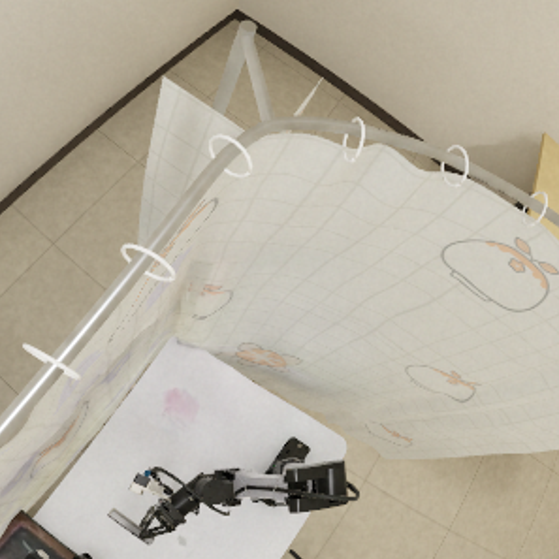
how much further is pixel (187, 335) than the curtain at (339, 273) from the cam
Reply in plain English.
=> Seen from the camera, pixel (187, 335) lies further off than the curtain at (339, 273) by about 28 cm.
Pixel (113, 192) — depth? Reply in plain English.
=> From the viewpoint of this photo, pixel (113, 192) is 214 cm away.
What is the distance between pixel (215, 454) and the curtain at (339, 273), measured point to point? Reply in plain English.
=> Between pixel (215, 454) and the curtain at (339, 273), the distance is 63 cm.
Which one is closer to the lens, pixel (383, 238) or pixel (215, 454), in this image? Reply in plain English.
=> Checking pixel (383, 238) against pixel (215, 454), the one with less depth is pixel (383, 238).
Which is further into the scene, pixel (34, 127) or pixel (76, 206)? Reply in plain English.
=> Comparing pixel (34, 127) with pixel (76, 206), the object at greater depth is pixel (76, 206).
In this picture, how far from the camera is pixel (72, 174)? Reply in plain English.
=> The estimated depth of pixel (72, 174) from the camera is 209 cm.
